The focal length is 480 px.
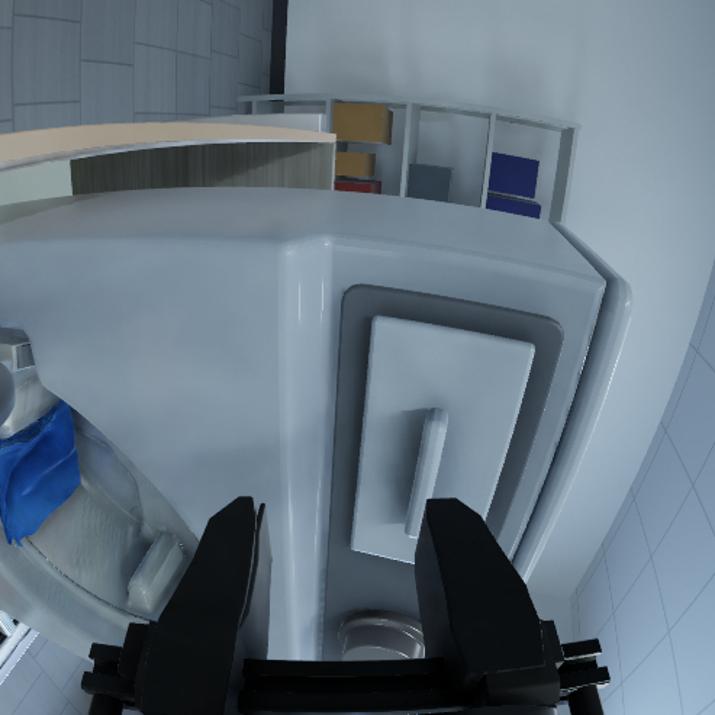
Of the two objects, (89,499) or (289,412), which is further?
(89,499)

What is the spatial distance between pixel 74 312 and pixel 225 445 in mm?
76

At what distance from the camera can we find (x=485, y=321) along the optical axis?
139 mm

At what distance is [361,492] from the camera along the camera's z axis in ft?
0.560

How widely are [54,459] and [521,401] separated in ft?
1.199

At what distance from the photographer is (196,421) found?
162 mm

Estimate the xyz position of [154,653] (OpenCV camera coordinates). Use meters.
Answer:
(-0.032, 0.046, 0.061)

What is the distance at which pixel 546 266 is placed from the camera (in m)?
0.133

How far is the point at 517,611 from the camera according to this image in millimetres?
72

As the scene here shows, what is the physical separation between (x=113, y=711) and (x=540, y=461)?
5.75 inches

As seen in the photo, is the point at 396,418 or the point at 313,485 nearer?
the point at 396,418

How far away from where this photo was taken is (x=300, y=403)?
15.6 cm

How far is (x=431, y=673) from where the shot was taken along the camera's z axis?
7.0cm

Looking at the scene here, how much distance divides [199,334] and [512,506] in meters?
0.126

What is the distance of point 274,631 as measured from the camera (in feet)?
0.688

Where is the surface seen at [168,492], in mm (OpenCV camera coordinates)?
(-78, 55, 183)

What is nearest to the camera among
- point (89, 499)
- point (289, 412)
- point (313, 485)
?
point (289, 412)

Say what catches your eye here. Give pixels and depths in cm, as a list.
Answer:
- blue rag [19,466]: 31.6 cm
- washing machine soap drawer [414,382]: 14.8 cm
